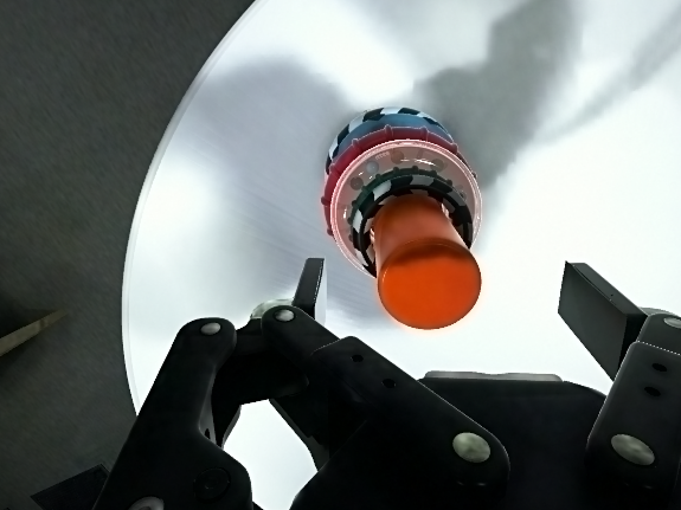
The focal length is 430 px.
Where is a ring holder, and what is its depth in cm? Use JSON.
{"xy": [435, 282], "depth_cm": 16.5}
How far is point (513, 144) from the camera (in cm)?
33.9
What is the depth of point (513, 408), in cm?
8.6
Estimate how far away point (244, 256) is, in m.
0.378
